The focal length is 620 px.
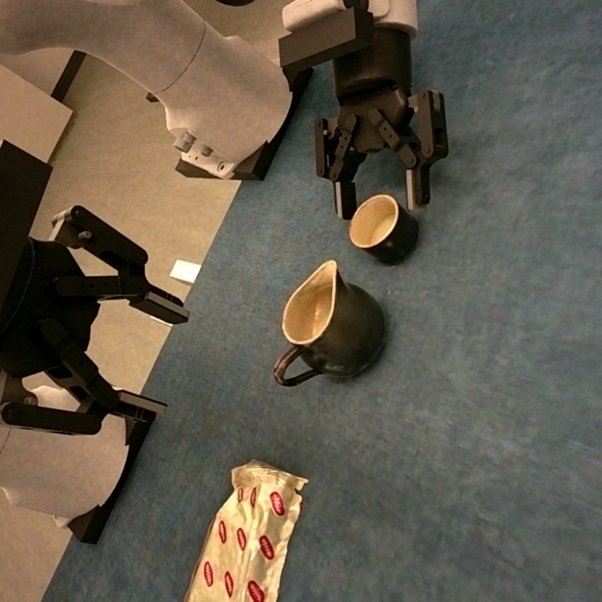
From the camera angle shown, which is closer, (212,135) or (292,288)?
(292,288)

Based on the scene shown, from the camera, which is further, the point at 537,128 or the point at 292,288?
the point at 292,288

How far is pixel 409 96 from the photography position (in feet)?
1.87

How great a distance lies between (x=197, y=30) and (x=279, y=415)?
45.6 centimetres

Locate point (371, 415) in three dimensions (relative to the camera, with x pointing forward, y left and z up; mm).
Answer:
(557, -63, -103)

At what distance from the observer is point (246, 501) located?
23.10 inches

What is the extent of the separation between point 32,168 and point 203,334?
494mm

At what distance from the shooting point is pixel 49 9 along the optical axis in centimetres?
63.0

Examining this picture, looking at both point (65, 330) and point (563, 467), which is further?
point (563, 467)

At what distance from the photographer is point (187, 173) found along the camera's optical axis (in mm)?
947

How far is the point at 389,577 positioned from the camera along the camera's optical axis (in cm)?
48.5

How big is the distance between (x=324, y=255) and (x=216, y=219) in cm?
166.8

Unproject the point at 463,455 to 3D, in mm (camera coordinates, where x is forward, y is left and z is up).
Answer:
(483, -126, -120)

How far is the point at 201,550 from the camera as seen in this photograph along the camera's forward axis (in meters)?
0.63

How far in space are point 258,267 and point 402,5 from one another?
0.33m

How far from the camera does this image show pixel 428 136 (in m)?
0.54

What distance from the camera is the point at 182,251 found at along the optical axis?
2.38 metres
